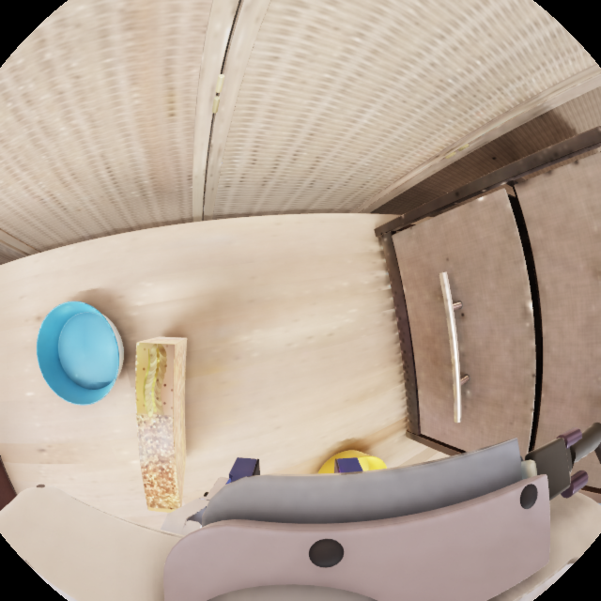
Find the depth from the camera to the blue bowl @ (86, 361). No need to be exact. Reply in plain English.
The blue bowl @ (86, 361) lies at roughly 0.24 m from the camera.

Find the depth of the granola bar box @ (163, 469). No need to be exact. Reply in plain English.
The granola bar box @ (163, 469) lies at roughly 0.17 m from the camera.

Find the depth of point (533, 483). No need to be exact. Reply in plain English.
Point (533, 483) lies at roughly 0.03 m from the camera.

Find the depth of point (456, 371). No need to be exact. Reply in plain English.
Point (456, 371) lies at roughly 0.27 m from the camera.

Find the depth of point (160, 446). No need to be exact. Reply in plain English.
Point (160, 446) lies at roughly 0.17 m from the camera.

